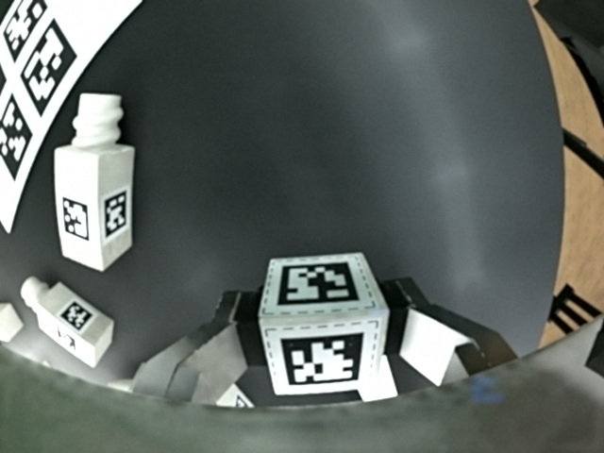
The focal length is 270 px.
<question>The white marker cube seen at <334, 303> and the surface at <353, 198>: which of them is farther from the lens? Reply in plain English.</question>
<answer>The surface at <353, 198> is further away.</answer>
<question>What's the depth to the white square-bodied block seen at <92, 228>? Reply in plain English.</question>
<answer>Maybe 96 millimeters.</answer>
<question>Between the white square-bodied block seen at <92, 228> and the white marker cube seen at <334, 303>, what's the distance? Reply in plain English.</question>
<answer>Just about 110 millimeters.</answer>
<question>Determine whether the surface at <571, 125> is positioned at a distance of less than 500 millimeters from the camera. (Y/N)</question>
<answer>N</answer>
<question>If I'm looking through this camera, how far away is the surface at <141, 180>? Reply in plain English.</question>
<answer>It's about 120 millimeters away.</answer>
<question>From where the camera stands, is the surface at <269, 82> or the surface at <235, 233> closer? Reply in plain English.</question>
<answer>Closer: the surface at <269, 82></answer>
